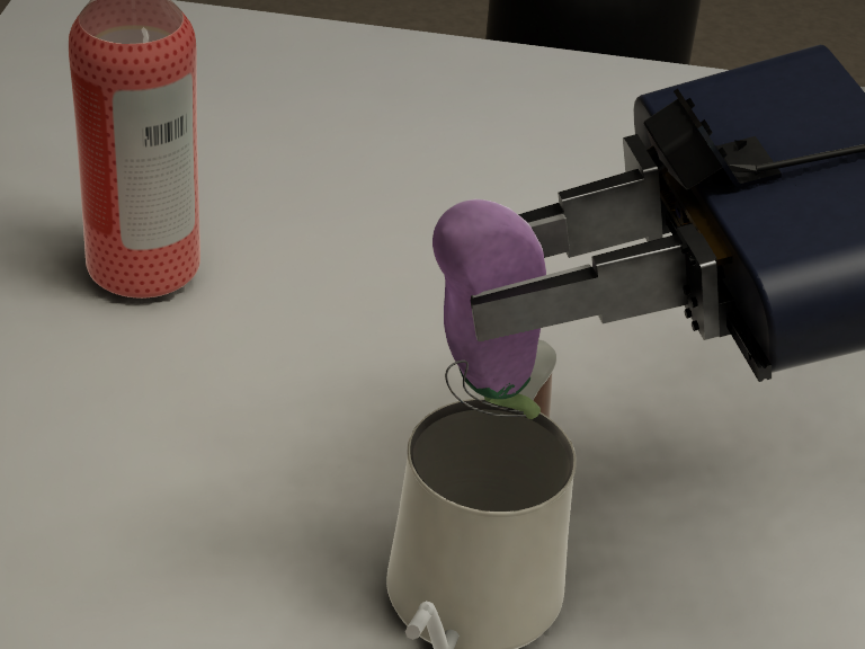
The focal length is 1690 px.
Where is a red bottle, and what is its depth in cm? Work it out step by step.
Location: (124, 132)
Edge pixels: (77, 149), (196, 147)
Apparent size = √((196 − 77)² + (149 − 147)²) = 119 px
Real size ≈ 6.1 cm
Depth = focal length × real size / apparent size = 1690 × 6.1 / 119 = 86.6 cm
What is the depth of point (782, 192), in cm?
64.7
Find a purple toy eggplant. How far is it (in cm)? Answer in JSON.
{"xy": [472, 251], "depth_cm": 63.5}
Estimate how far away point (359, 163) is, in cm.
104.4
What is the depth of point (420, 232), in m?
0.99
